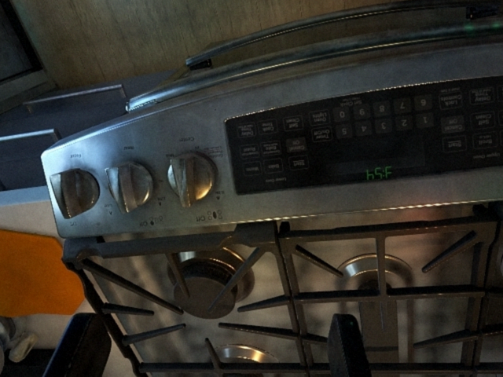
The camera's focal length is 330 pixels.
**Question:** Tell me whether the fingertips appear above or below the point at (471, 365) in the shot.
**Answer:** above

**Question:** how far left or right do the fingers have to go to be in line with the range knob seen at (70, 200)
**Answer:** left 190 millimeters

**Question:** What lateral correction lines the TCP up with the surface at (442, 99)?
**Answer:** right 191 millimeters

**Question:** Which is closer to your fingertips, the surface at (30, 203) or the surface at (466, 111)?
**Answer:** the surface at (466, 111)

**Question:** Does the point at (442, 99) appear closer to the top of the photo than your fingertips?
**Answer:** yes

